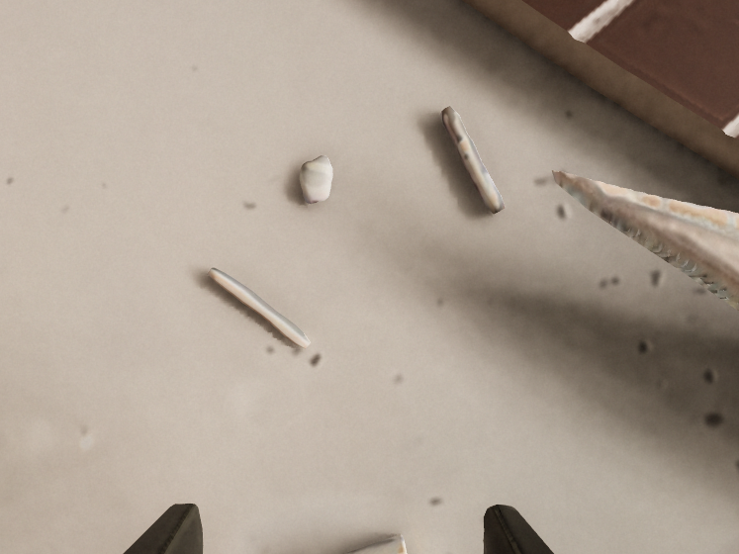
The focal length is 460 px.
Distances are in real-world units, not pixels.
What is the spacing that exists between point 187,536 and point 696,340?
150 millimetres

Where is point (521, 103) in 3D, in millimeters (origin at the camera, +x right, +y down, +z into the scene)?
(47, -54, 144)

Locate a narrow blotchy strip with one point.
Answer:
(481, 185)

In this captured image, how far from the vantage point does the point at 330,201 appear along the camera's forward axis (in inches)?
5.64

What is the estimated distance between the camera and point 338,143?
0.143 m

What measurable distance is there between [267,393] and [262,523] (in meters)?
0.041

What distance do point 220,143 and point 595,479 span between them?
6.13 inches

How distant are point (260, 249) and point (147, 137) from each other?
0.166 feet

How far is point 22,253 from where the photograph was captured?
0.141 m

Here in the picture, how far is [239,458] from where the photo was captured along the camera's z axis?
143 millimetres

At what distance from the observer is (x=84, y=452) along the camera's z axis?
14.2 centimetres

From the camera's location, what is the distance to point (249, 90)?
5.62 inches

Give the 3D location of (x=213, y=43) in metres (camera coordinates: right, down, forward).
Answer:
(-0.049, -0.074, 0.142)

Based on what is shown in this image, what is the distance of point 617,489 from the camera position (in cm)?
14.5

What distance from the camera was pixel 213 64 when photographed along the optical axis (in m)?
0.142
